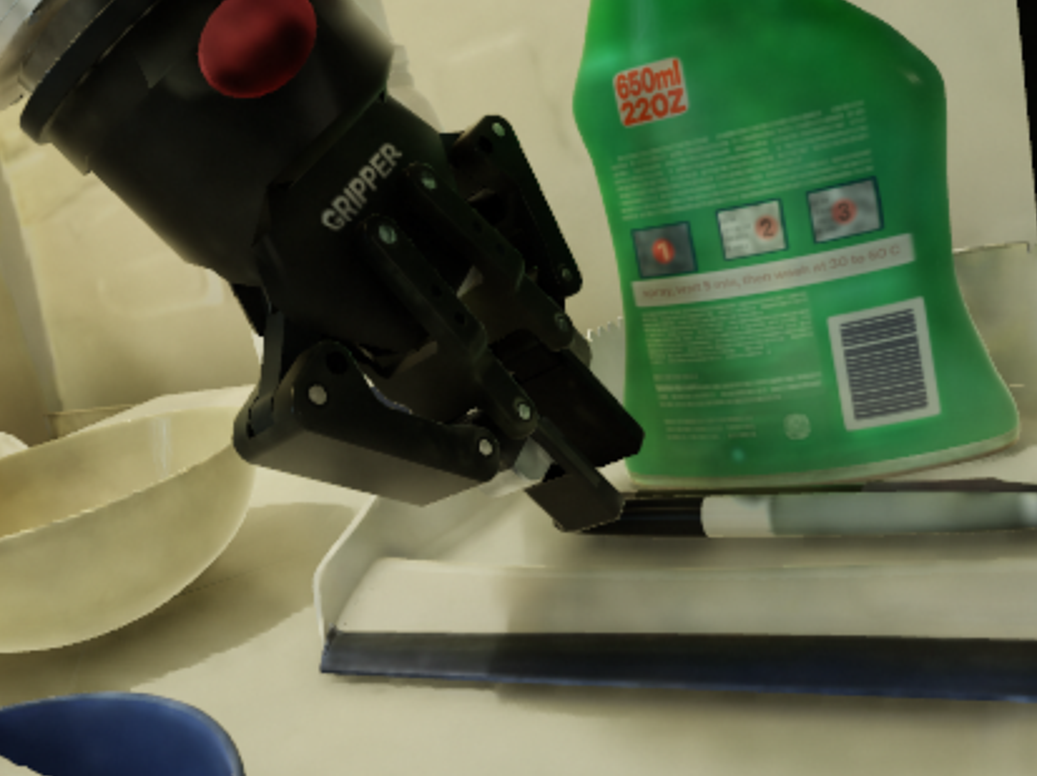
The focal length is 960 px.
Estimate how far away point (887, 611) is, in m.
0.205
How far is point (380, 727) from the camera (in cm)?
22.8
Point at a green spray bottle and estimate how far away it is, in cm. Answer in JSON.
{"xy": [802, 136], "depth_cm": 27.4}
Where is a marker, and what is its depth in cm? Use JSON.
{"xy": [972, 508], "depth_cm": 23.7}
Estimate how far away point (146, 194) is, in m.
0.214
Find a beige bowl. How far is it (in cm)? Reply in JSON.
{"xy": [182, 475], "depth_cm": 29.9}
